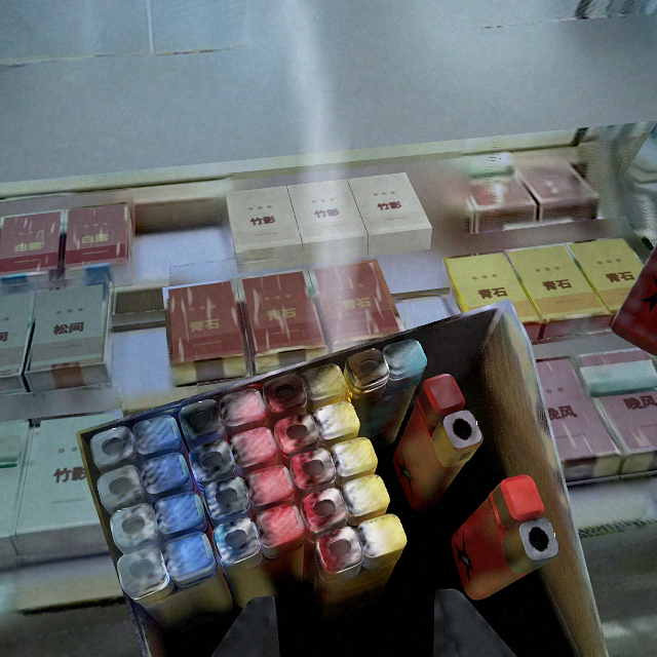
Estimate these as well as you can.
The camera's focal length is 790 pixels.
How far away is the lighter at (348, 568) from the hand's fingertips?
Answer:
9.5 cm
With respect to the TCP, which is closer, pixel (548, 616) or pixel (151, 465)?
Answer:
pixel (151, 465)
Does the TCP fall short of the blue lighter at (184, 574) after 14 cm along its heading?
Answer:
no
Along the line the hand is pointing, how far ahead of the fingertips does pixel (252, 459) lie?
Answer:
9.6 cm
